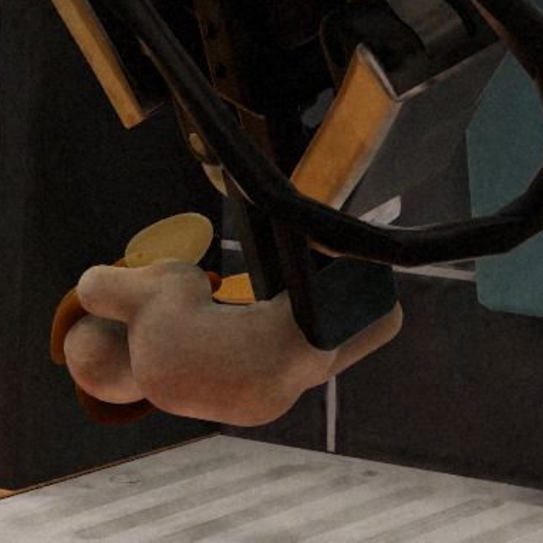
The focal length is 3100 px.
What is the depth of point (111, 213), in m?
0.75
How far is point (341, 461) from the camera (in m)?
0.77
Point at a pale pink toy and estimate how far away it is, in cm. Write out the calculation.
Position in the image: (218, 358)
Endpoints: (150, 224), (282, 414)
Apparent size = √((282 − 150)² + (414 − 224)²) = 231 px
Physical size ≈ 5.0 cm
Distance from the camera = focal length × physical size ÷ apparent size = 3100 × 5.0 ÷ 231 = 67.1 cm
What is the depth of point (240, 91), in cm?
57.9
